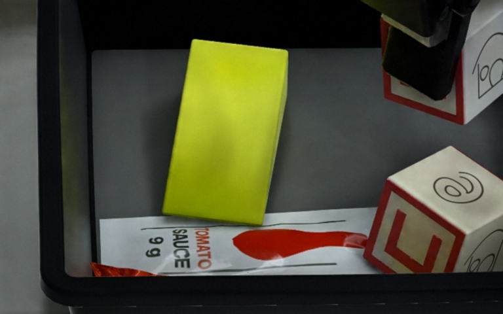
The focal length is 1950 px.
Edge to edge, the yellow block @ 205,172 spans 3.1 cm.
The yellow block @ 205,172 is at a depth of 57.3 cm.
